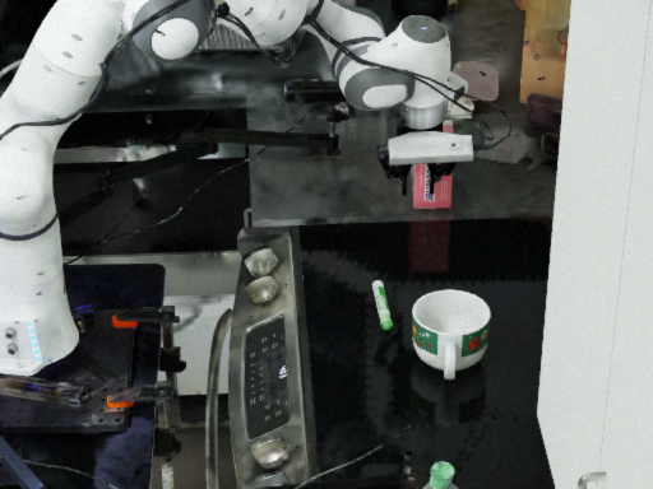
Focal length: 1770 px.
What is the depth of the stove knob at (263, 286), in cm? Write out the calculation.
Real size: about 5.3 cm
Edges: (250, 295), (276, 279)
Size in pixels = sqrt((276 - 250)^2 + (295 - 279)^2) = 31 px
Depth = focal length * real size / size in pixels = 1770 * 5.3 / 31 = 302.6 cm
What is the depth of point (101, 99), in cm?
354.6
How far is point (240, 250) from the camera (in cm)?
313.2
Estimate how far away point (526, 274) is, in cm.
300.2
